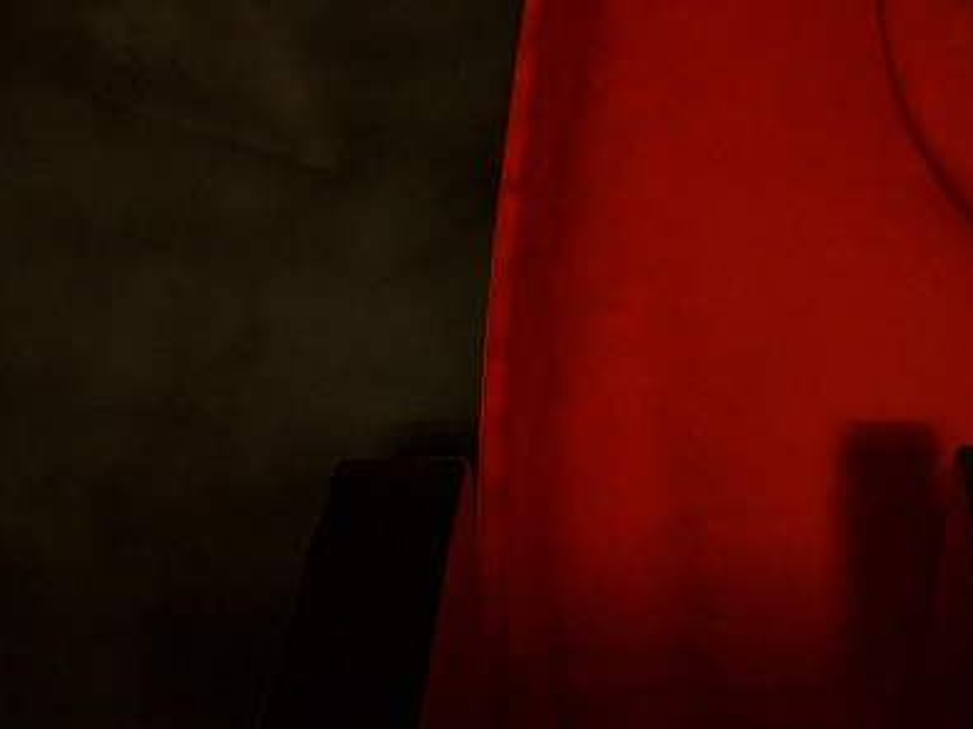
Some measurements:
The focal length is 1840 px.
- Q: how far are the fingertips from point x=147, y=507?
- It measures 0.058 m.
